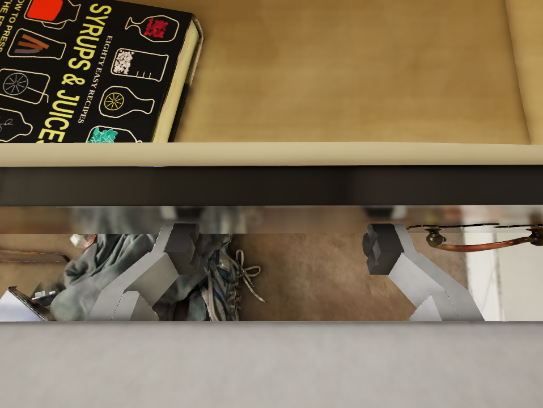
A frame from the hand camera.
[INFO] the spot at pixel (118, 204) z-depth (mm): 75
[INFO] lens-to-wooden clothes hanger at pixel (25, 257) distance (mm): 705
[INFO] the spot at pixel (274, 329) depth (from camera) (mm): 74
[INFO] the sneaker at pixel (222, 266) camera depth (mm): 616
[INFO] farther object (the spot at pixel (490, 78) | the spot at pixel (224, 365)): spot at pixel (490, 78)
